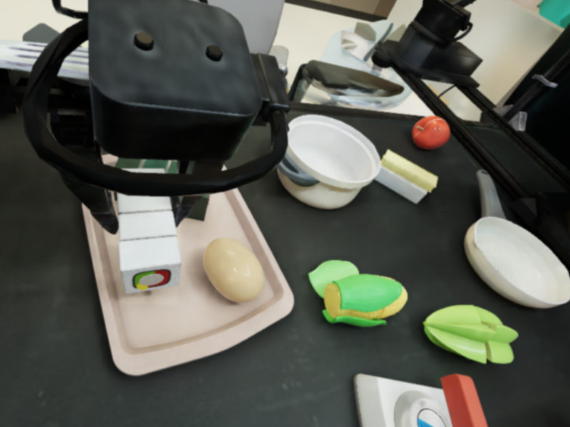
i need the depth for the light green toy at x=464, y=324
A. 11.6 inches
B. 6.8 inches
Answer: A
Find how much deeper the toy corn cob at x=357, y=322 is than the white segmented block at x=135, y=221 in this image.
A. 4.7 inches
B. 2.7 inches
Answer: B
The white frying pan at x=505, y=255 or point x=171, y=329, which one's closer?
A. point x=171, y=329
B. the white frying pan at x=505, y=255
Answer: A
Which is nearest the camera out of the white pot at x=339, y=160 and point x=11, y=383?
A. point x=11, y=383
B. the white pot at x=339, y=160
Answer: A
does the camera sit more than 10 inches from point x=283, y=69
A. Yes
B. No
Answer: B
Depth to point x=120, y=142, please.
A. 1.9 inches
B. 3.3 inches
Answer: B
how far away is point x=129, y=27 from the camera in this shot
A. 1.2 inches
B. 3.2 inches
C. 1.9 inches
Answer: B
